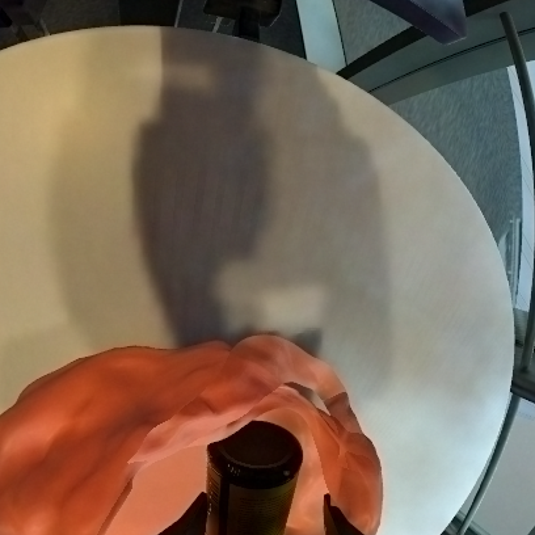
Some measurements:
Work out how much the end effector should move sideways and vertically to point at the surface at (286, 257). Give it in inches.
Right 0.4 in and up 5.2 in.

How far does the hand need to go straight ahead to be even with the surface at (428, 451) in inches?
5.2 in.

Relative to my fingertips, how far to the side is the surface at (424, 426) in inches?
Right 5.7 in.

What forward advance puts the fingertips level with the surface at (286, 257) in inches?
0.3 in.

Do we move right or left to line up with the surface at (428, 451)?
Right.

